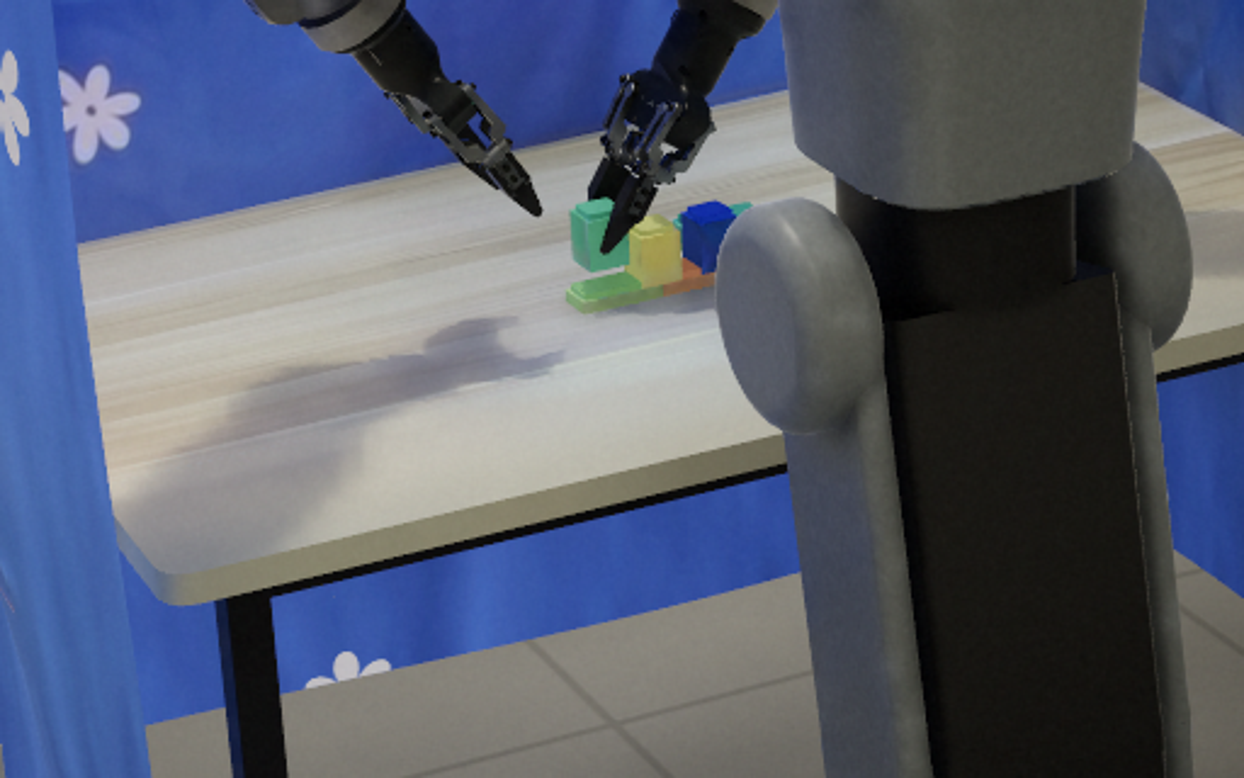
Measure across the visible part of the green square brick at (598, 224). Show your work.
Actual size ~ 5.0 cm
Edges: (597, 199), (601, 269)
Size in pixels = sqrt((601 - 597)**2 + (269 - 199)**2) = 70 px
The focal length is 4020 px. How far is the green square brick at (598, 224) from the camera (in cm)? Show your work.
Depth = focal length * actual size / size in pixels = 4020 * 5.0 / 70 = 287.1 cm
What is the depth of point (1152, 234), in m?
2.45
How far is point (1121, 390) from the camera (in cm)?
245.4
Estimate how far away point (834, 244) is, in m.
2.38
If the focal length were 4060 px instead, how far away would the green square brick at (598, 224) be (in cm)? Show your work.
Depth = focal length * actual size / size in pixels = 4060 * 5.0 / 70 = 290.0 cm
